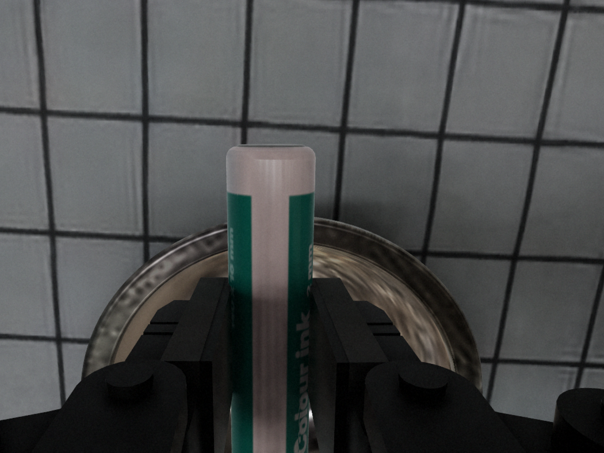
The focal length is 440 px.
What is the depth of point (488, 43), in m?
0.16
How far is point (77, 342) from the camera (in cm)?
18.9
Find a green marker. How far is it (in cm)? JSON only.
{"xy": [279, 235], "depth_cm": 7.5}
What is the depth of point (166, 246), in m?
0.18
